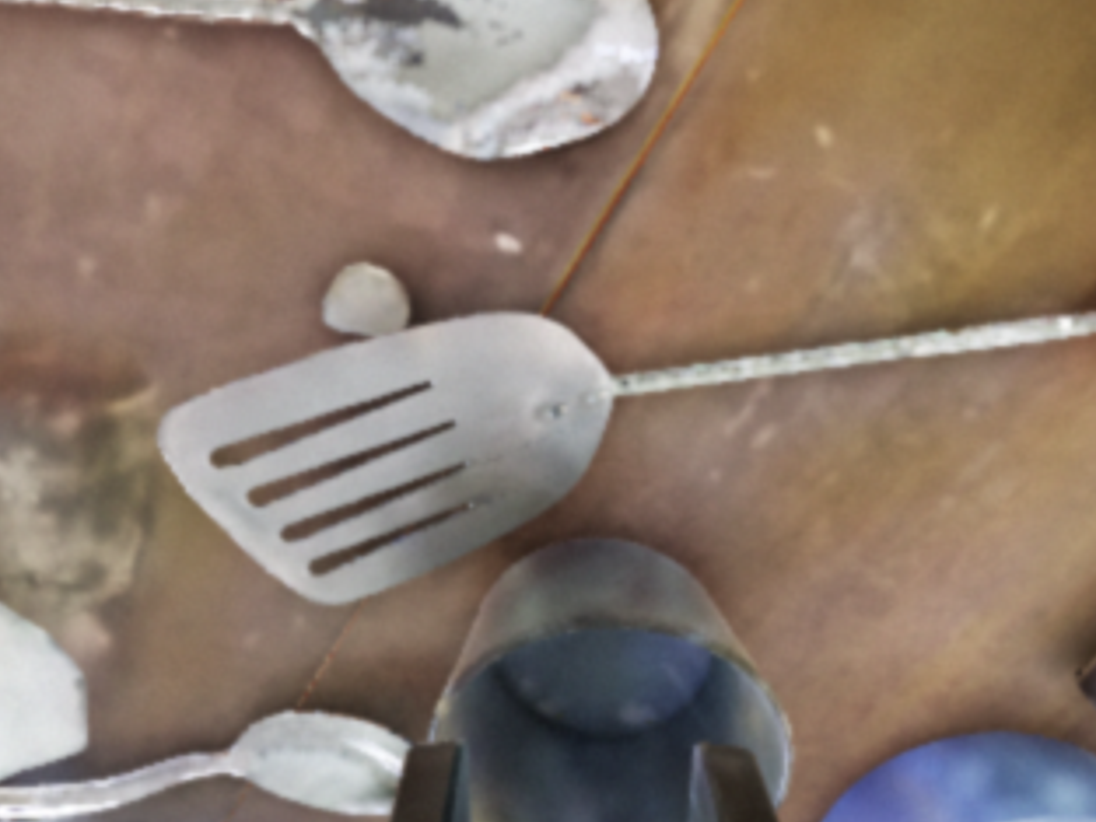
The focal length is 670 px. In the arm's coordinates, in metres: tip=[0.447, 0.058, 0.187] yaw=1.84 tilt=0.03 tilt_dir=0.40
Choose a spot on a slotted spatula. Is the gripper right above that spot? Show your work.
Slotted spatula: at (540, 400)
Going straight down, the gripper lands at: (564, 463)
Error right in the image ≈ -0.005 m
Error up in the image ≈ 0.020 m
Image right, in the arm's axes = (cos(yaw), sin(yaw)) = (cos(1.84), sin(1.84)) = (-0.266, 0.964)
Image up, in the arm's axes = (-sin(yaw), cos(yaw)) = (-0.964, -0.266)
Move = error right * image right + error up * image up = -0.005 * (-0.266, 0.964) + 0.020 * (-0.964, -0.266) = (-0.018, -0.010) m
Target = tip + move = (0.447, 0.058) + (-0.018, -0.010) = (0.429, 0.048) m
Distance to move = sqrt((-0.018)^2 + (-0.010)^2) = 0.021 m
Lined up (within 0.02 m)? 0.021 >= 0.02, so no
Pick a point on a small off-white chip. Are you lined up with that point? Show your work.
Small off-white chip: at (351, 309)
Going straight down, the gripper lands at: (564, 463)
Error right in the image ≈ -0.048 m
Error up in the image ≈ 0.040 m
Image right, in the arm's axes = (cos(yaw), sin(yaw)) = (cos(1.84), sin(1.84)) = (-0.266, 0.964)
Image up, in the arm's axes = (-sin(yaw), cos(yaw)) = (-0.964, -0.266)
Move = error right * image right + error up * image up = -0.048 * (-0.266, 0.964) + 0.040 * (-0.964, -0.266) = (-0.026, -0.057) m
Target = tip + move = (0.447, 0.058) + (-0.026, -0.057) = (0.421, 0.001) m
Distance to move = sqrt((-0.026)^2 + (-0.057)^2) = 0.063 m
Lined up (within 0.02 m)? 0.063 >= 0.02, so no
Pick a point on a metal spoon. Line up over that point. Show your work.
Metal spoon: at (453, 26)
Going straight down, the gripper lands at: (564, 463)
Error right in the image ≈ -0.023 m
Error up in the image ≈ 0.099 m
Image right, in the arm's axes = (cos(yaw), sin(yaw)) = (cos(1.84), sin(1.84)) = (-0.266, 0.964)
Image up, in the arm's axes = (-sin(yaw), cos(yaw)) = (-0.964, -0.266)
Move = error right * image right + error up * image up = -0.023 * (-0.266, 0.964) + 0.099 * (-0.964, -0.266) = (-0.089, -0.049) m
Target = tip + move = (0.447, 0.058) + (-0.089, -0.049) = (0.358, 0.009) m
Distance to move = sqrt((-0.089)^2 + (-0.049)^2) = 0.102 m
Lined up before the move (within 0.02 m)? 0.102 >= 0.02, so no
